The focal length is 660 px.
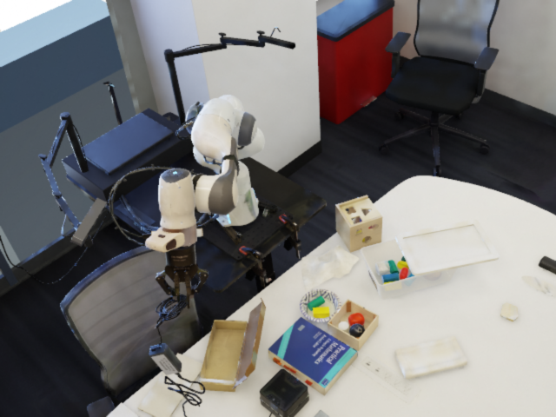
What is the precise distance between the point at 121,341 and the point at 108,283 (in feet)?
0.772

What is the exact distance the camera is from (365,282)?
8.214 ft

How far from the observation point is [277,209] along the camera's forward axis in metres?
2.591

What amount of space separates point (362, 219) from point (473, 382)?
740mm

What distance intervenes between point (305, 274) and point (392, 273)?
0.334 m

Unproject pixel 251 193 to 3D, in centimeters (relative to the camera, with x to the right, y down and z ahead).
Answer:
(-10.0, -5.7, 247.5)

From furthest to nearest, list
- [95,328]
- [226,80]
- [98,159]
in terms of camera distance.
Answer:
[226,80]
[98,159]
[95,328]

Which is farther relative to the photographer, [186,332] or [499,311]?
[186,332]

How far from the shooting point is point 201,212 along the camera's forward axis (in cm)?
167.1

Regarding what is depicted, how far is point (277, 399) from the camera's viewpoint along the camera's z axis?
2094 millimetres

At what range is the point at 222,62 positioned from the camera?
10.743 feet

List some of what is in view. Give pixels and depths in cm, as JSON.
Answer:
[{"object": "blue book", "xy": [328, 354], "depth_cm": 223.0}, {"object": "crumpled cloth", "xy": [314, 271], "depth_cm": 255.1}, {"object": "cream rectangular block", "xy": [424, 357], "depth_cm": 222.3}, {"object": "white bin lid", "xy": [473, 249], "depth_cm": 243.0}]

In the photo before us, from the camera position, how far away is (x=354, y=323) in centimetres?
231.9

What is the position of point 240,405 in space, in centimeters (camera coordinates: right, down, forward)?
(-12.5, 65.0, 216.6)

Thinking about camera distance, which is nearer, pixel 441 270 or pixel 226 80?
pixel 441 270

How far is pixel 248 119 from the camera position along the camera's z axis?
1963mm

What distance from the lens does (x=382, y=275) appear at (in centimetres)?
247.9

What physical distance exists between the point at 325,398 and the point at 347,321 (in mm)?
317
